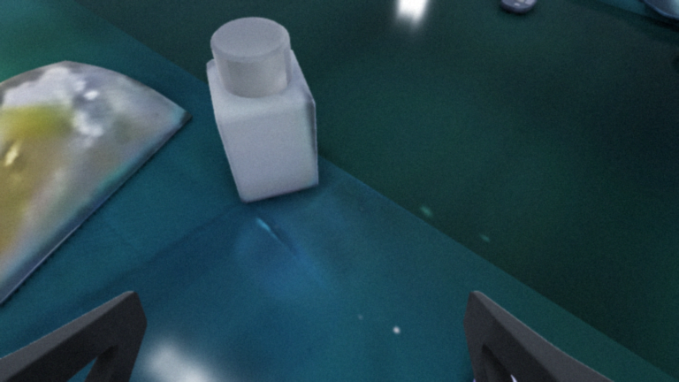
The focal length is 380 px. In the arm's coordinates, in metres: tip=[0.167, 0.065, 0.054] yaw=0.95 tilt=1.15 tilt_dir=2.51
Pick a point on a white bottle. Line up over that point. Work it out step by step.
White bottle: at (249, 137)
Where the gripper would land: (314, 376)
Error right in the picture ≈ -0.038 m
Error up in the picture ≈ 0.110 m
Picture right, in the arm's axes = (cos(yaw), sin(yaw)) = (cos(0.95), sin(0.95)) = (0.582, 0.813)
Picture up, in the arm's axes = (-sin(yaw), cos(yaw)) = (-0.813, 0.582)
Move = error right × picture right + error up × picture up = -0.038 × (0.582, 0.813) + 0.110 × (-0.813, 0.582) = (-0.112, 0.033) m
Target = tip + move = (0.167, 0.065) + (-0.112, 0.033) = (0.055, 0.098) m
Length of the move = √((-0.112)² + 0.033²) = 0.117 m
Lined up before the move (within 0.02 m)? 0.117 ≥ 0.02, so no
